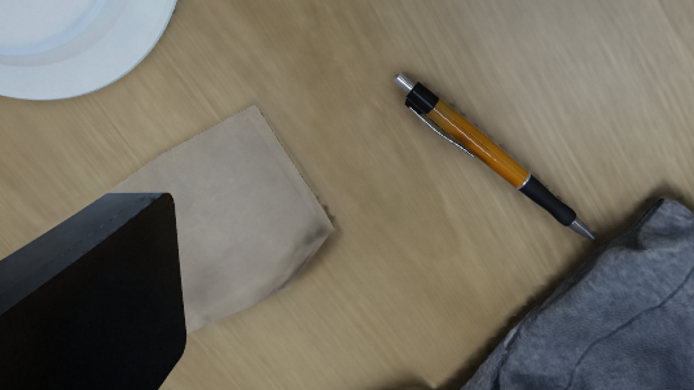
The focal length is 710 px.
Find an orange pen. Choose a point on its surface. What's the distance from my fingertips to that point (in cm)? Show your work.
Where the fingertips would meet: pixel (460, 245), depth: about 9.8 cm
Orange pen: pixel (474, 136), depth: about 36.4 cm
Ahead = object depth - fingertip depth = 36.4 - 9.8 = 26.6 cm
Right of the fingertips: about 1.0 cm
Down from the fingertips: about -2.3 cm
Straight-line distance = sqrt(ahead^2 + right^2 + down^2) = sqrt(26.6^2 + 1.0^2 + (-2.3)^2) = 26.7 cm
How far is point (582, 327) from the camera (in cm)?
38.5
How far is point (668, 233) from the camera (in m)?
0.36
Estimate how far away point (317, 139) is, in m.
0.38
